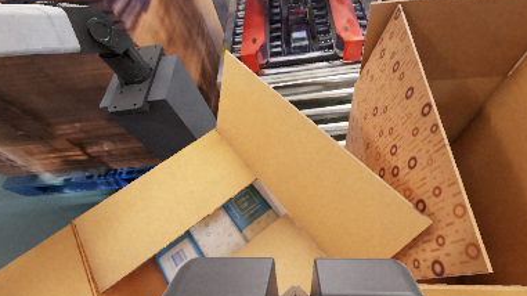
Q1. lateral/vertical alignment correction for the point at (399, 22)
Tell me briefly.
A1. You'd go 130 mm to the right and 189 mm up.

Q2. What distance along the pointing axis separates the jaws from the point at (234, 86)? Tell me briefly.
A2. I'd say 242 mm.

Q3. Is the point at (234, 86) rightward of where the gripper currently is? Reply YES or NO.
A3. NO

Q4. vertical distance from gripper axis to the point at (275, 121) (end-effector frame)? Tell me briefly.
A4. Estimate: 78 mm up.

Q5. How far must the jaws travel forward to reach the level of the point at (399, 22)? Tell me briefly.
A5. Close to 242 mm.

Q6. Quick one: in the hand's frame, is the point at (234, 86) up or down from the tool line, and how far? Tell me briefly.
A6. Nudge it 114 mm up.

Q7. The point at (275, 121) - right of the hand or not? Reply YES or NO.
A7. NO

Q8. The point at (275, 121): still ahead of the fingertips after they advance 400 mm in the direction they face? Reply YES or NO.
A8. NO

